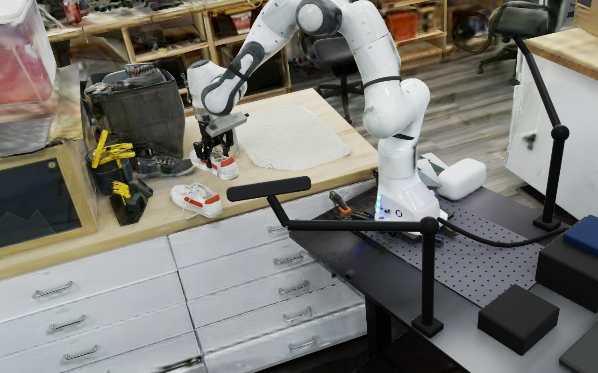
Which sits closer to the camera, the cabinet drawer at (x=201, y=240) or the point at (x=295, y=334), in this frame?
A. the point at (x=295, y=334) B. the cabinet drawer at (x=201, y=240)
B. the cabinet drawer at (x=201, y=240)
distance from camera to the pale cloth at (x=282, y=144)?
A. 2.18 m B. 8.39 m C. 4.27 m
A. 2.18 m
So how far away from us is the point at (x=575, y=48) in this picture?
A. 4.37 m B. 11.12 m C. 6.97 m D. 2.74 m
D. 2.74 m
